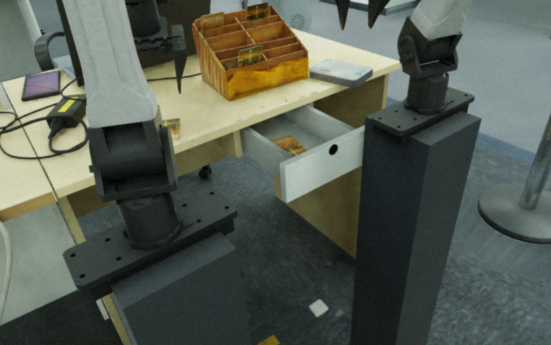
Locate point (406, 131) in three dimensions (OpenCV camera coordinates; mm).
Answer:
(210, -65, 669)

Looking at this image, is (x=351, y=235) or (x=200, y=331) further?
(x=351, y=235)

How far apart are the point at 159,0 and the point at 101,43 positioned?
1.316ft

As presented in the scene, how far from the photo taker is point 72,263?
0.463 meters

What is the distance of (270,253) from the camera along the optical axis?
153.0cm

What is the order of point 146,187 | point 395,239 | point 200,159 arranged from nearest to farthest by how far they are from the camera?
point 146,187
point 395,239
point 200,159

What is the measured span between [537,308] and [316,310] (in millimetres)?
675

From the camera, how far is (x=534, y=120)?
2.243m

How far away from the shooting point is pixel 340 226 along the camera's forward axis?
4.852 feet

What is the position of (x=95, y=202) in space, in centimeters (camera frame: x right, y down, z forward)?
(-54.9, 9.1, 127.7)

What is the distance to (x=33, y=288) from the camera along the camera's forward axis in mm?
1344

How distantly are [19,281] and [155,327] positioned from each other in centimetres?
108.1

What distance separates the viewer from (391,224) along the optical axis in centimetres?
81.0

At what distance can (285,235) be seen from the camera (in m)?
1.605

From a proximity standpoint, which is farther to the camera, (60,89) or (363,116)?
(363,116)

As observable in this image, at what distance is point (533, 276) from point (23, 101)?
1.566m

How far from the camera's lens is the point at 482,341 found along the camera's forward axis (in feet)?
3.890
